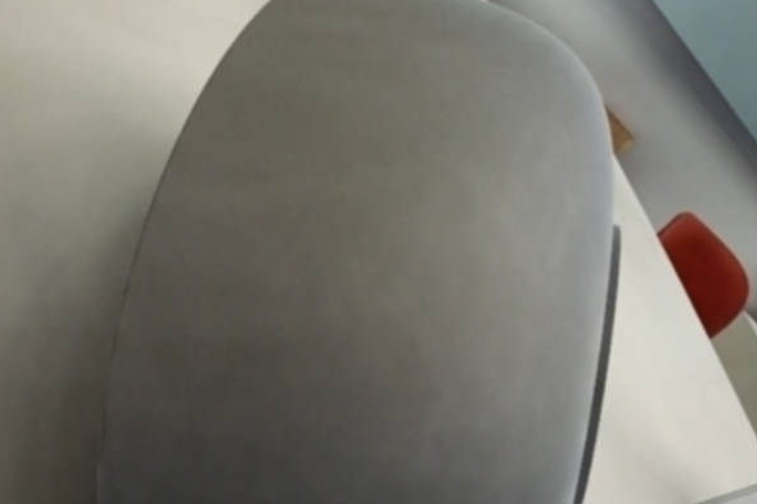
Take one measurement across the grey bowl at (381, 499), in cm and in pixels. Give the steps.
Real size ≈ 7.7 cm
Edges: (124, 289), (605, 385)
Size in pixels = √((605 - 124)² + (385 - 289)²) = 490 px
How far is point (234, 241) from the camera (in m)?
0.081
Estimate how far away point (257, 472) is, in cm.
7.8
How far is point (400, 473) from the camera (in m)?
0.076
